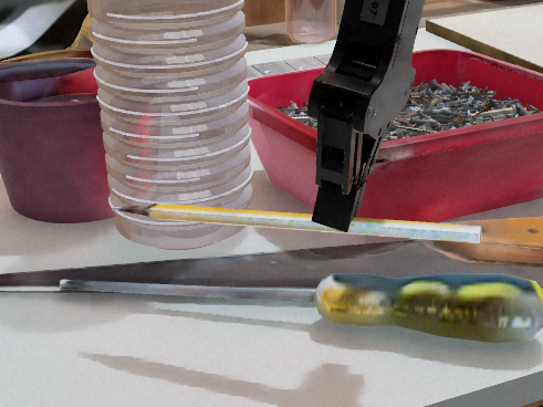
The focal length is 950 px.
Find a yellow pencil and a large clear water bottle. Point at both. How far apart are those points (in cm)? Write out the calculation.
Yellow pencil: pixel (378, 229), depth ≈ 43.0 cm
Large clear water bottle: pixel (158, 61), depth ≈ 51.6 cm
Offset across the image ≈ 14.5 cm
Depth offset = 51.6 - 43.0 = 8.6 cm
Straight-line distance = sqrt(offset across the image^2 + depth offset^2) = sqrt(14.5^2 + 8.6^2) = 16.9 cm
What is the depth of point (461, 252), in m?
0.552
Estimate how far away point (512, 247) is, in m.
0.537
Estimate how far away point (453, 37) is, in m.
0.990
